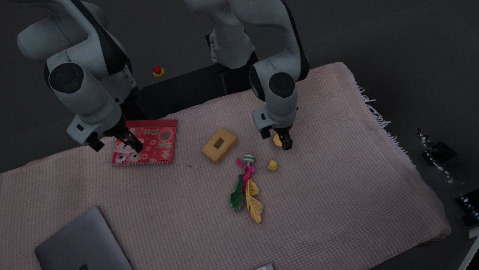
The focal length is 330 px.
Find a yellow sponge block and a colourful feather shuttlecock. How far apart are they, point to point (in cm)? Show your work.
Yellow sponge block: at (219, 153), depth ≈ 112.6 cm
Colourful feather shuttlecock: at (251, 204), depth ≈ 104.7 cm
Offset in the image plane ≈ 19.3 cm
Depth offset = 112.6 - 104.7 = 7.9 cm
Distance = √(offset in the image plane² + depth offset²) = √(19.3² + 7.9²) = 20.9 cm
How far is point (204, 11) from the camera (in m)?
1.04
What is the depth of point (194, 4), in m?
1.01
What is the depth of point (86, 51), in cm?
75.3
